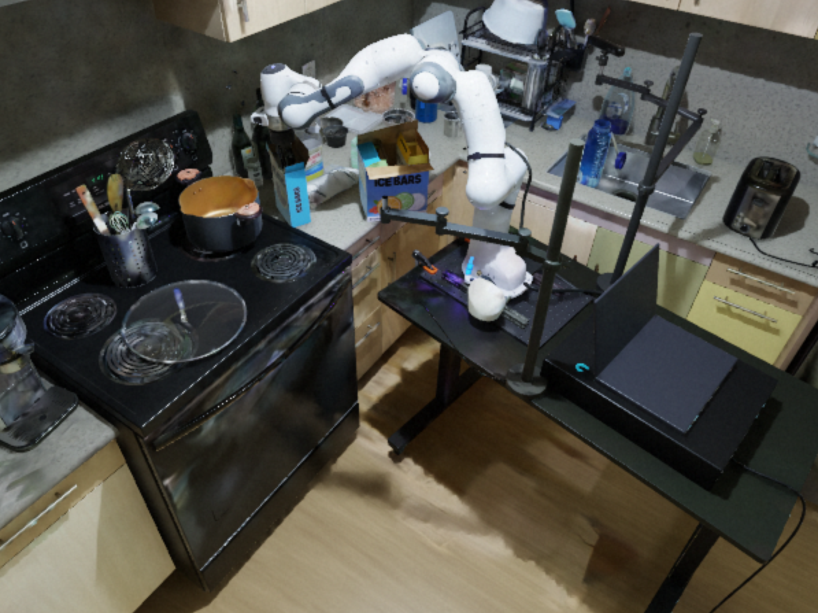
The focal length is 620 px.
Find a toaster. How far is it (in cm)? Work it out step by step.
Location: (777, 187)
Opposite edges: (742, 235), (779, 159)
Size in pixels = √((779 − 742)² + (235 − 159)²) = 85 px
Physical size ≈ 29.4 cm
Depth = focal length × physical size ÷ size in pixels = 620 × 29.4 ÷ 85 = 214.4 cm
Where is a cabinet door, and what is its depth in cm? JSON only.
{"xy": [50, 594], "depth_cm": 147.8}
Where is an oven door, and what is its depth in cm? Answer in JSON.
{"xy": [308, 357], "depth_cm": 185.9}
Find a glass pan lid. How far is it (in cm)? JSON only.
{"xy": [197, 332], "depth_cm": 152.9}
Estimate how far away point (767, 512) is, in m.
1.41
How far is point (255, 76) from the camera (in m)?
2.19
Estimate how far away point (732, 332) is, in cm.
220.5
